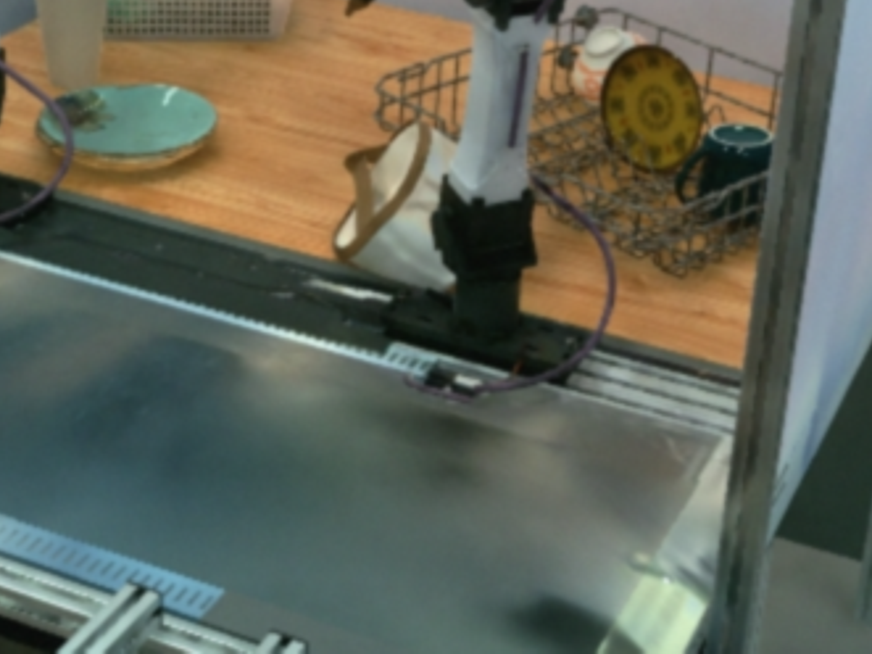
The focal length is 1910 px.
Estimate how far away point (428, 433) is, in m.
1.69
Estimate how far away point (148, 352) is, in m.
1.78
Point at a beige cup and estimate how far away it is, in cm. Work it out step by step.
Location: (80, 38)
Edges: (40, 30), (102, 30)
Span in the image = 102 - 40 = 62 px
Actual span: about 7.4 cm
Distance = focal length * actual span / span in the image = 1910 * 7.4 / 62 = 228.0 cm
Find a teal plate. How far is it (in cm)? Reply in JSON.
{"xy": [133, 127], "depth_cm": 219.8}
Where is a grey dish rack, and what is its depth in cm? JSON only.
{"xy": [567, 54], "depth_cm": 243.9}
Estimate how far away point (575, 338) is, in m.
1.81
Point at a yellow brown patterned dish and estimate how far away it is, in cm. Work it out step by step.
Location: (654, 85)
Edges: (652, 45), (652, 166)
Span in the image = 166 - 45 = 121 px
Actual span: about 14.1 cm
Distance = focal length * actual span / span in the image = 1910 * 14.1 / 121 = 222.6 cm
